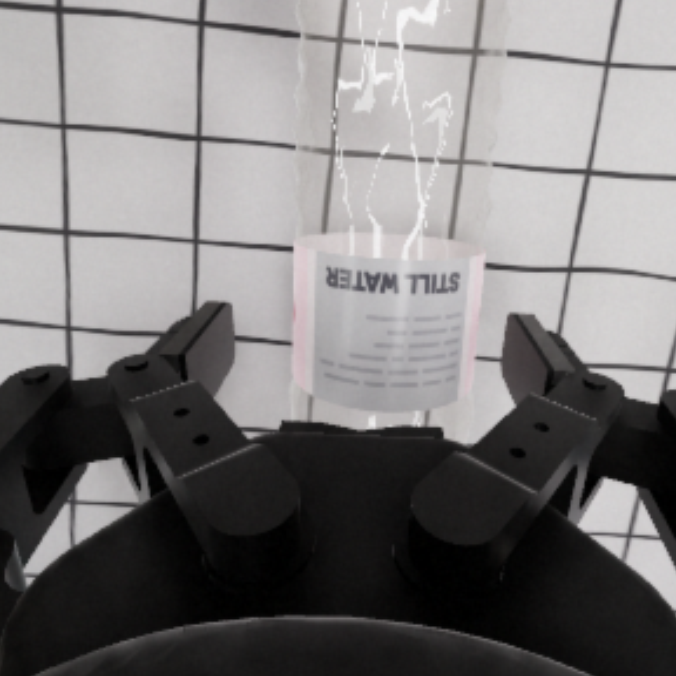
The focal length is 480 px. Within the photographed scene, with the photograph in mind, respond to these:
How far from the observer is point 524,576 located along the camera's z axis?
0.212 feet

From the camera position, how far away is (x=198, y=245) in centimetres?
18.1

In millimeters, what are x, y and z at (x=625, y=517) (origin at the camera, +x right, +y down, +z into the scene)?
(128, 74, 212)

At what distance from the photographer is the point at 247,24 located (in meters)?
0.154

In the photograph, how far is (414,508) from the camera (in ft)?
0.209

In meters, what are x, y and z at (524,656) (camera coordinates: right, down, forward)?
(0.012, 0.020, 0.033)

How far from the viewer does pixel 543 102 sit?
0.156 meters

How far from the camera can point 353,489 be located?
7.9 cm

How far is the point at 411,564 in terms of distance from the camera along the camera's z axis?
0.066 m

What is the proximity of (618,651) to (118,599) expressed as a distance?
58 millimetres

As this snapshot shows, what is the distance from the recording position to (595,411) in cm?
9.4

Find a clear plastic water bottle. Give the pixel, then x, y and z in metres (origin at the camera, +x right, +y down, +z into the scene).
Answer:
(395,268), at (0.016, -0.020, 0.120)
